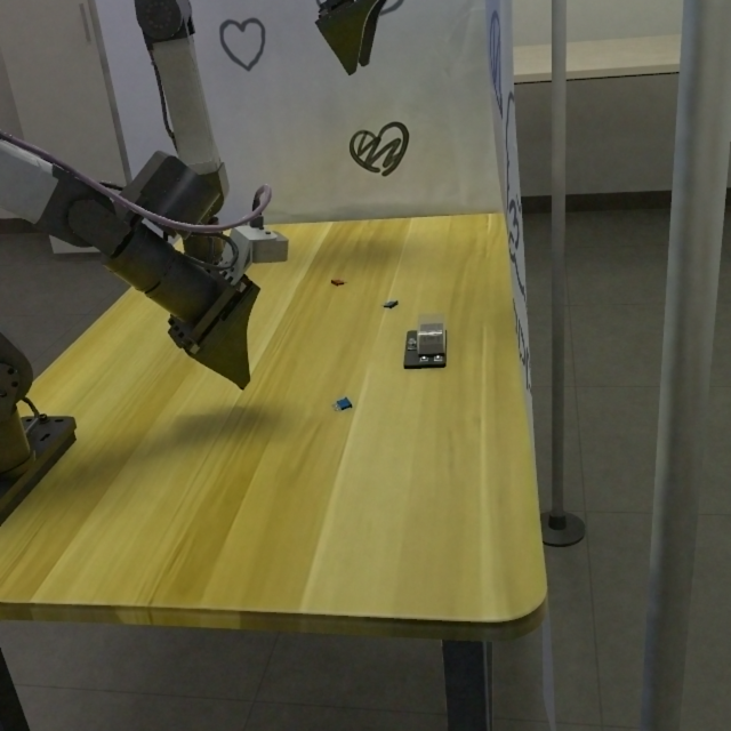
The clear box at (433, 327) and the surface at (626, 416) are 1.44 m apart.
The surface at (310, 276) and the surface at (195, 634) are 0.81 m apart.
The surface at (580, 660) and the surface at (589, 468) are 0.63 m apart.
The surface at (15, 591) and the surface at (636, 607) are 1.29 m apart.
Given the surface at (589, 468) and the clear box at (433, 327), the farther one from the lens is the surface at (589, 468).
